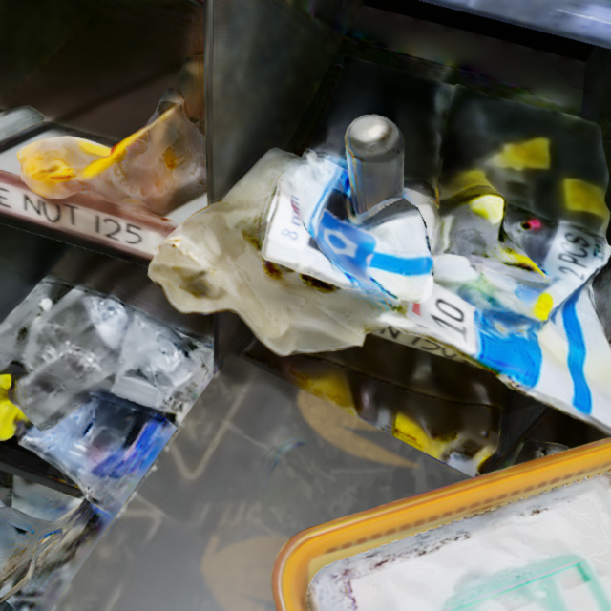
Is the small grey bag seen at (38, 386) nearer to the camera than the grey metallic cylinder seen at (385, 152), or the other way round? Depth-wise, of the grey metallic cylinder seen at (385, 152) and the small grey bag seen at (38, 386), the nearer is the grey metallic cylinder.
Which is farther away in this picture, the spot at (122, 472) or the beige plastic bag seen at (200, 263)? From the camera's viewpoint, the farther of the spot at (122, 472) and the beige plastic bag seen at (200, 263) is the spot at (122, 472).
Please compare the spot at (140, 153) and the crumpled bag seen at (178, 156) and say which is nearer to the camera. Comparing the spot at (140, 153) and the crumpled bag seen at (178, 156), the smaller distance from the camera belongs to the spot at (140, 153).
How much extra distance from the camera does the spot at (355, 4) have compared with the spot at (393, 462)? The front-to-back separation from the spot at (393, 462) back to the spot at (355, 4) is 15.8 cm.
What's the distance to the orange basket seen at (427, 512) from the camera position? The camera's distance to the orange basket seen at (427, 512) comes out to 35.8 cm.
